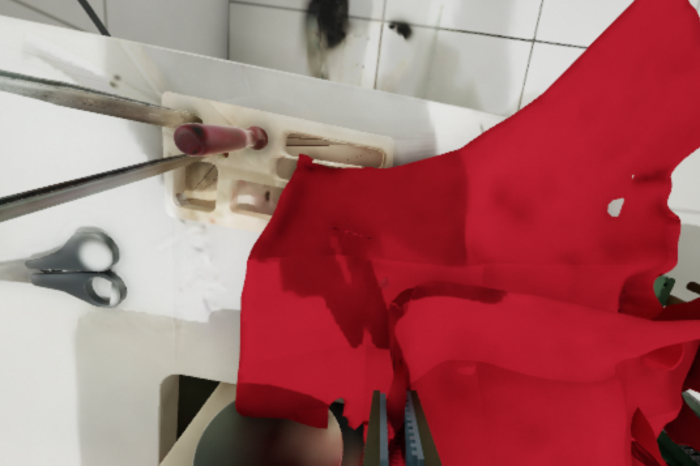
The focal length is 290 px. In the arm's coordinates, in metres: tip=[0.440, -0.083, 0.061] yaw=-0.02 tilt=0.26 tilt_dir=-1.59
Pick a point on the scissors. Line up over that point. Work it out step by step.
Scissors: at (75, 261)
Spot straight below the gripper: (392, 363)
Gap right in the image ~ -0.212 m
Gap up in the image ~ 0.061 m
Image right, in the arm's axes = (cos(yaw), sin(yaw)) = (cos(-0.02), sin(-0.02)) = (1.000, -0.020)
Image up, in the arm's axes = (-sin(yaw), cos(yaw)) = (0.020, 1.000)
Move = gap right * image right + gap up * image up = -0.212 * (1.000, -0.020) + 0.061 * (0.020, 1.000) = (-0.211, 0.065) m
New position = tip + move = (0.440, -0.083) + (-0.211, 0.065) = (0.229, -0.018) m
Length of the move = sqrt((-0.211)**2 + 0.065**2) = 0.221 m
Lined up to begin with (within 0.02 m)? 0.221 >= 0.02, so no
